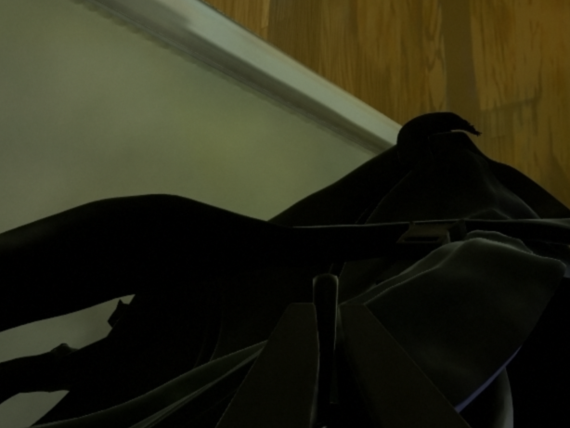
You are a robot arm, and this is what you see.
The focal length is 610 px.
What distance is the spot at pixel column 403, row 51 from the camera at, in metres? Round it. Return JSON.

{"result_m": 1.5}

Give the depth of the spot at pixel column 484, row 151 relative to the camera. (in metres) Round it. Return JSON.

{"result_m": 1.3}

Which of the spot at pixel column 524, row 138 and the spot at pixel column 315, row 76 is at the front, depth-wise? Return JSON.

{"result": "spot at pixel column 315, row 76"}

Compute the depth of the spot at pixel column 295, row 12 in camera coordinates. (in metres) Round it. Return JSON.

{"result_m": 1.7}

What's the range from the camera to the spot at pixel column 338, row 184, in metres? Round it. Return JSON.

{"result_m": 0.5}

